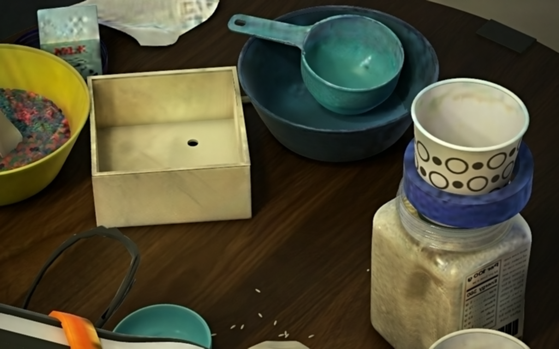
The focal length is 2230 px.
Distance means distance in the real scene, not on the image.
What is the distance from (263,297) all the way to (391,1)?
412 millimetres

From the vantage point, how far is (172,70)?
2.047m

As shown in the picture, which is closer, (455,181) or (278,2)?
(455,181)

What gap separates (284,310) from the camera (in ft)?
5.954

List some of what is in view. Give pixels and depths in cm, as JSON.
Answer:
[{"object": "yellow bowl", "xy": [40, 66], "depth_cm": 196.8}, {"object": "blue ring", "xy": [471, 216], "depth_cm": 165.6}, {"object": "teal scoop", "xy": [345, 59], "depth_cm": 201.8}, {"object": "wooden box", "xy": [131, 167], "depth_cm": 194.0}, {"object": "patterned cup", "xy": [453, 116], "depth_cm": 170.3}]

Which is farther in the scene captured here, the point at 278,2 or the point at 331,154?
the point at 278,2

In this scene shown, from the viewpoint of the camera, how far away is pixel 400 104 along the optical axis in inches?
78.46

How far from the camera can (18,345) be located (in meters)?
1.214

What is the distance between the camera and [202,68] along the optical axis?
195.0 centimetres

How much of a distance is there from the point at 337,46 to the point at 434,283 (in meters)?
0.370

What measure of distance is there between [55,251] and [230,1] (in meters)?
0.747

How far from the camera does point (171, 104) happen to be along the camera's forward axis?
1969mm

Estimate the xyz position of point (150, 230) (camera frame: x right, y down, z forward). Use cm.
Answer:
(-10.9, 4.8, 188.7)

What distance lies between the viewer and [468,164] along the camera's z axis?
1634 mm

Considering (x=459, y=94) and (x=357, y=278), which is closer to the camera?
(x=459, y=94)

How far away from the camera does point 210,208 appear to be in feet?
6.181

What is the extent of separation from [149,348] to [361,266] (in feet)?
1.945

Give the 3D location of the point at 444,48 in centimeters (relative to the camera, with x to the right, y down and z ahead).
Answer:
(15.2, -11.7, 206.5)
